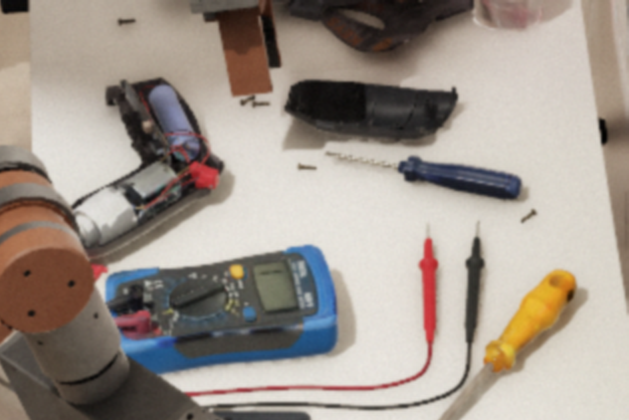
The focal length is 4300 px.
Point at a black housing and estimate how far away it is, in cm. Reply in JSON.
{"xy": [393, 112], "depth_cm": 290.5}
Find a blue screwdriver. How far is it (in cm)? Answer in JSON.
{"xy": [508, 188], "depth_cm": 282.3}
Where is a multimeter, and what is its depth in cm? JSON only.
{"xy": [209, 313], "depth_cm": 273.6}
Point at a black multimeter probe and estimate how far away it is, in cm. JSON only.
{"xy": [476, 269], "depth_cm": 277.6}
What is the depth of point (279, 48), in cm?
297.2
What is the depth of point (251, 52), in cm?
279.8
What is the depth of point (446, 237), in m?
2.816
